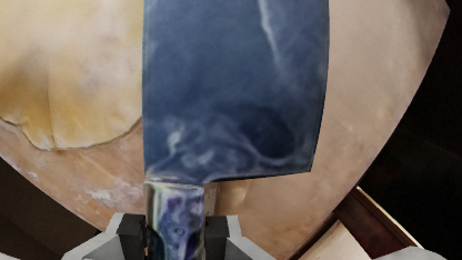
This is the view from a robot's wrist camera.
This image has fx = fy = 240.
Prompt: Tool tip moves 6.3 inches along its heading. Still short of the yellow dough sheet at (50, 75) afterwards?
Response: No

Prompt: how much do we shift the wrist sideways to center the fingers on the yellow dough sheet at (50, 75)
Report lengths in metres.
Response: I'd say 0.109 metres left.

